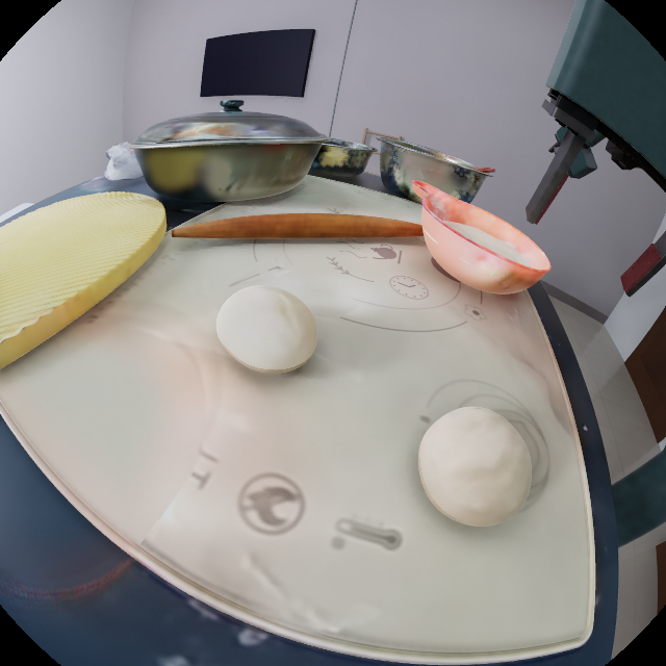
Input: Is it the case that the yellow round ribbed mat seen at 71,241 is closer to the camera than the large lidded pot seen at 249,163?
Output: Yes.
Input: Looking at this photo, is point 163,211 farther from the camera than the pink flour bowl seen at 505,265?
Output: Yes.
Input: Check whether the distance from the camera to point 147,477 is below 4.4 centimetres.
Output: No.
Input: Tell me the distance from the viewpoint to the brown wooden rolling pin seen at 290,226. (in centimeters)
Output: 29.2 centimetres.
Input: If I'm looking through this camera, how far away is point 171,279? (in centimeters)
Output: 22.6 centimetres.
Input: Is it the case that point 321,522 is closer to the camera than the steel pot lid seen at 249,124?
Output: Yes.
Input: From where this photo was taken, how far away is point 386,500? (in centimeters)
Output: 12.5 centimetres.
